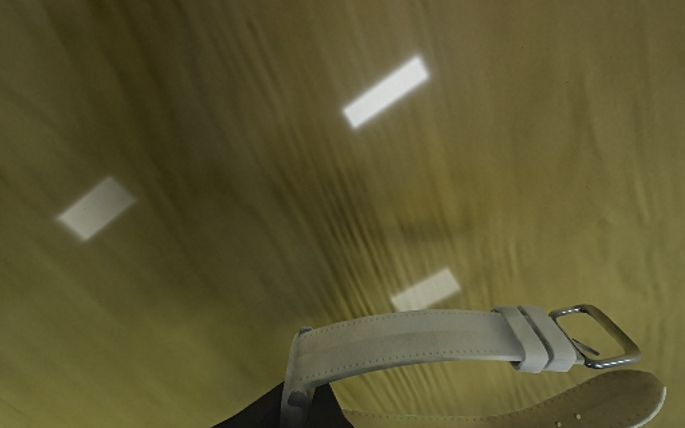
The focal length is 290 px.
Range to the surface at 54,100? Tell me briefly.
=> Seen from the camera, the surface at 54,100 lies at a depth of 10.7 centimetres.
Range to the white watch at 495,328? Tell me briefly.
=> Seen from the camera, the white watch at 495,328 lies at a depth of 7.3 centimetres.
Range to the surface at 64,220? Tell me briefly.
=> Seen from the camera, the surface at 64,220 lies at a depth of 12.6 centimetres.
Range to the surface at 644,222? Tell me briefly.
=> Seen from the camera, the surface at 644,222 lies at a depth of 13.1 centimetres.
